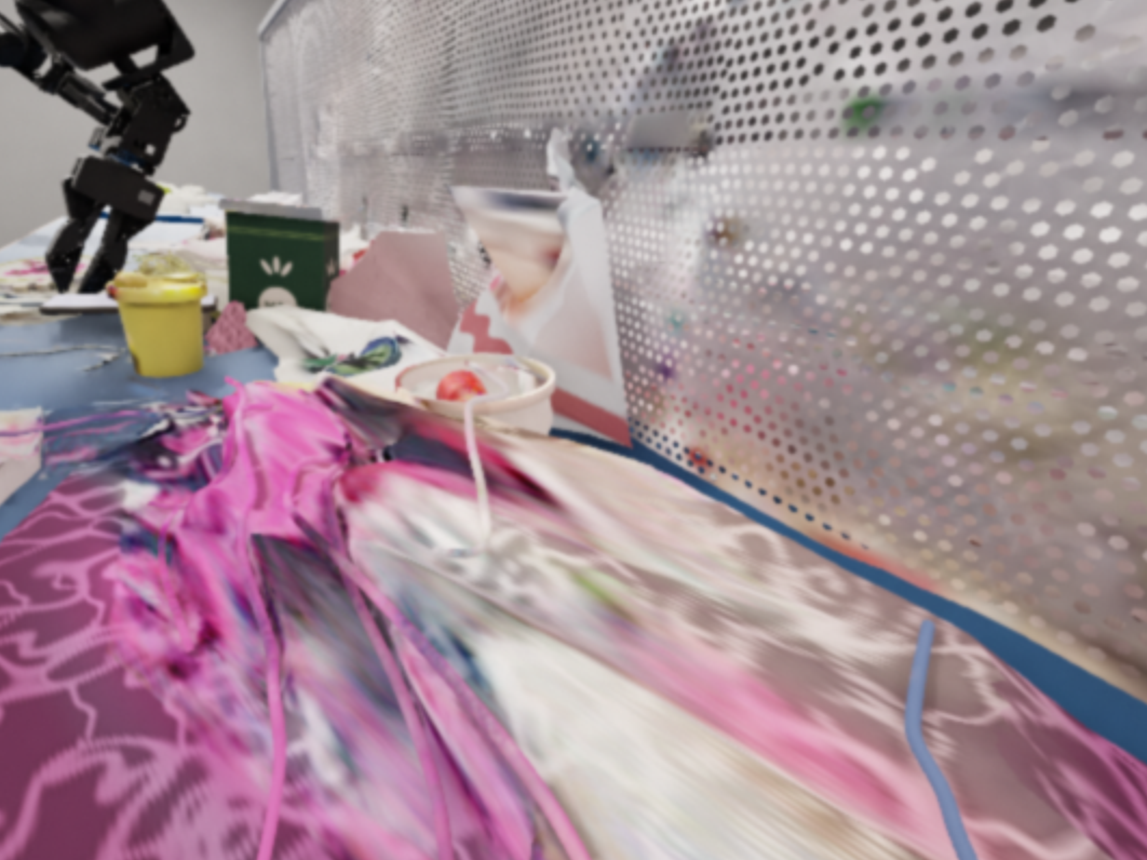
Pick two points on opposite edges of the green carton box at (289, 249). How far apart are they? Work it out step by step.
Physical span ≈ 11.3 cm
Edges: (287, 304), (292, 205)
Span in the image = sqrt((292 - 287)^2 + (304 - 205)^2) = 99 px
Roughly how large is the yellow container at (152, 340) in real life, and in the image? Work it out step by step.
Physical span ≈ 7.1 cm
Edges: (159, 303), (161, 378)
Span in the image = sqrt((161 - 159)^2 + (378 - 303)^2) = 75 px
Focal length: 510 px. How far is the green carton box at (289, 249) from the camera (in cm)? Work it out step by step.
Distance from the camera = focal length * physical span / span in the image = 510 * 11.3 / 99 = 58.2 cm
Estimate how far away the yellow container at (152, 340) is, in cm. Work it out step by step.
Distance from the camera = focal length * physical span / span in the image = 510 * 7.1 / 75 = 48.3 cm
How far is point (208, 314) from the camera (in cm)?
61.0
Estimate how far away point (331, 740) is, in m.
0.175
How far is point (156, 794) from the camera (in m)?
0.159
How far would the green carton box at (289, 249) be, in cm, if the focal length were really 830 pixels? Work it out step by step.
Distance from the camera = focal length * physical span / span in the image = 830 * 11.3 / 99 = 94.7 cm
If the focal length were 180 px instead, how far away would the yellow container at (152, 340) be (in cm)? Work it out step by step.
Distance from the camera = focal length * physical span / span in the image = 180 * 7.1 / 75 = 17.0 cm
